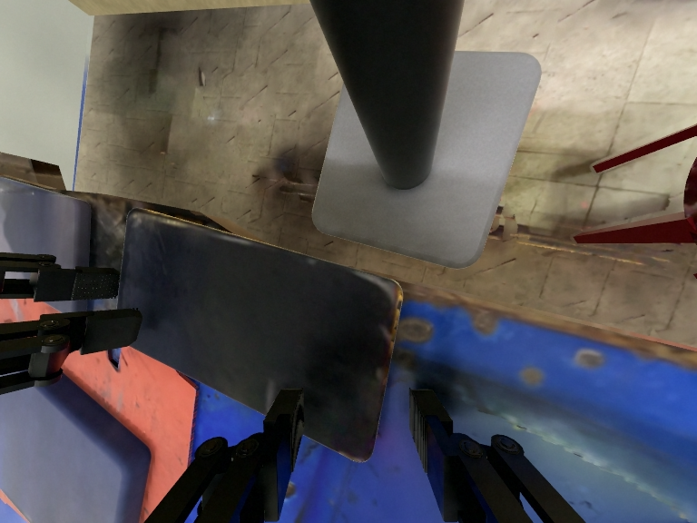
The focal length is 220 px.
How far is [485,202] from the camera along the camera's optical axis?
52.8 centimetres

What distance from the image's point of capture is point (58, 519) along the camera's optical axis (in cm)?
14.5

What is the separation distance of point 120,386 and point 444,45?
367 mm

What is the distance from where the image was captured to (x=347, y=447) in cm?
9.1

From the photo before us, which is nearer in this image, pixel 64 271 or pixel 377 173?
pixel 64 271

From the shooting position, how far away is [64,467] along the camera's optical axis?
5.54 inches

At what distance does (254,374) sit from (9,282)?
0.466ft

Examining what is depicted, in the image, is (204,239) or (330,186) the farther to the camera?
(330,186)

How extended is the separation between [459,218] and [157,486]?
24.28 inches

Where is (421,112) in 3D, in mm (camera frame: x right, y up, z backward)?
(90, 184, -272)

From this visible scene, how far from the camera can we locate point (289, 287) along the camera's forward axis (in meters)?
0.098

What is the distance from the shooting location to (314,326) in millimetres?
95

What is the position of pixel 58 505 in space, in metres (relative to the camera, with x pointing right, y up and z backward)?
(-0.189, -0.159, -0.144)

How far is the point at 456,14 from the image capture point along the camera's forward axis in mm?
184

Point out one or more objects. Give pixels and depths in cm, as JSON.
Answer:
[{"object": "black phone", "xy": [184, 284], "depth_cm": 11.6}, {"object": "red stool", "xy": [683, 231], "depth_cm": 39.5}]

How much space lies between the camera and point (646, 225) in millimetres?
452

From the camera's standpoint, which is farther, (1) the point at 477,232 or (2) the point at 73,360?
(1) the point at 477,232

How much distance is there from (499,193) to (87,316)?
0.660m
